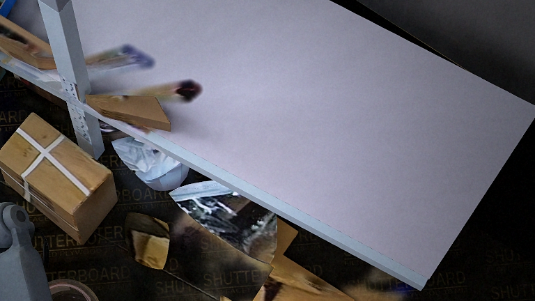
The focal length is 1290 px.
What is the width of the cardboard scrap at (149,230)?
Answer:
Around 0.4 ft, I'd say.
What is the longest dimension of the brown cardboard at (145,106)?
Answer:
Roughly 0.6 ft.
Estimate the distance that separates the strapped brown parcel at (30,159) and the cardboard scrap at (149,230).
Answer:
That's roughly 1.2 ft.
